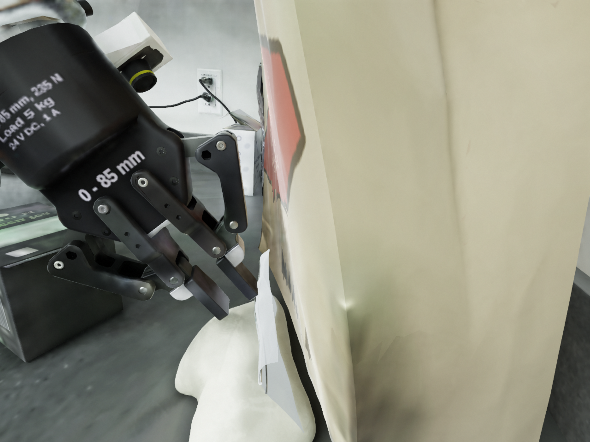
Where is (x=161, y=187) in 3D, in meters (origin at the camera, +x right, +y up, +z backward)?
(-0.072, 0.018, -0.177)

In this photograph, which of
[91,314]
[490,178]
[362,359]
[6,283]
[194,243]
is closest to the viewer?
[362,359]

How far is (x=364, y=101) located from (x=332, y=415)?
0.137 m

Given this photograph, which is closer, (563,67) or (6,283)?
(563,67)

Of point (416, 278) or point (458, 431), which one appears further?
point (458, 431)

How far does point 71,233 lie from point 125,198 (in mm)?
42

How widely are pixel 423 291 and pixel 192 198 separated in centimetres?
14.9

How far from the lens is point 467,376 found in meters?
0.148

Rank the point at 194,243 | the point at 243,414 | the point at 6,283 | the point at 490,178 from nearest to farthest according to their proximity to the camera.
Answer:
the point at 490,178, the point at 243,414, the point at 6,283, the point at 194,243

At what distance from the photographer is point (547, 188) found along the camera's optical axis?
14.0 cm

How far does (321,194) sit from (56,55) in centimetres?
13.8

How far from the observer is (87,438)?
8.25 inches

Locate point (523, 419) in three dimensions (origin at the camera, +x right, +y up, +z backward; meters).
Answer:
(0.119, -0.104, -0.170)

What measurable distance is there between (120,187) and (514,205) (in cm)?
19.5

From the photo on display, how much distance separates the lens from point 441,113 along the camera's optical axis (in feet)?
0.427

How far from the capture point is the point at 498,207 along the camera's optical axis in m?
0.140

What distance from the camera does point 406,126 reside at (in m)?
0.112

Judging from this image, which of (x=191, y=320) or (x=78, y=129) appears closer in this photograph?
(x=78, y=129)

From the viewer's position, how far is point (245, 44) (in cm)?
80.4

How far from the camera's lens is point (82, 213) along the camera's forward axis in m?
0.181

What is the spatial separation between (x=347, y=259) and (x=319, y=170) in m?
0.030

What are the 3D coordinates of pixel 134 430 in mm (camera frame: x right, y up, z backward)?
(-106, -139, -216)

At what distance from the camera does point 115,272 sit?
0.197 metres
